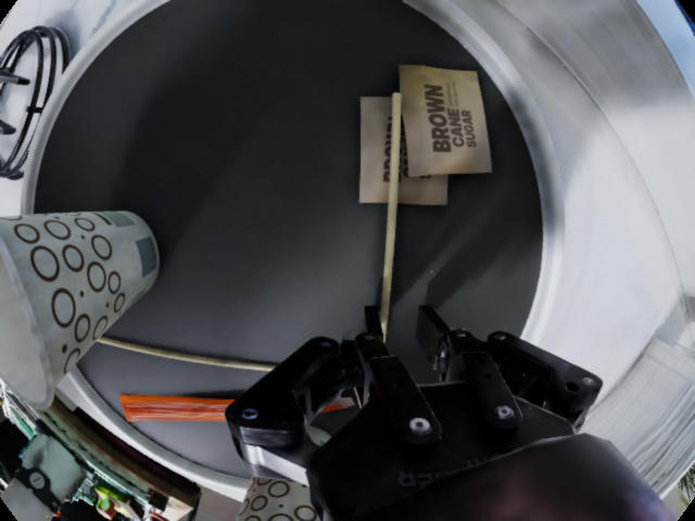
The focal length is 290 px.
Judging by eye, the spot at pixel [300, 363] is 99 millimeters from the camera.
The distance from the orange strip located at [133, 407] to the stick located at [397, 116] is 309 millimeters.
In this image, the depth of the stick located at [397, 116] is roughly 138 millimeters.
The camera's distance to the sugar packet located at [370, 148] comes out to 149 millimeters.
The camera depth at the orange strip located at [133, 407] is 189 millimeters.
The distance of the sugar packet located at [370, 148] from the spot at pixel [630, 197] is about 275 millimeters.
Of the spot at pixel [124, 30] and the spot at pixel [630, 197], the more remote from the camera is the spot at pixel [630, 197].
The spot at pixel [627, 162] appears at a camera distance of 178 millimeters.
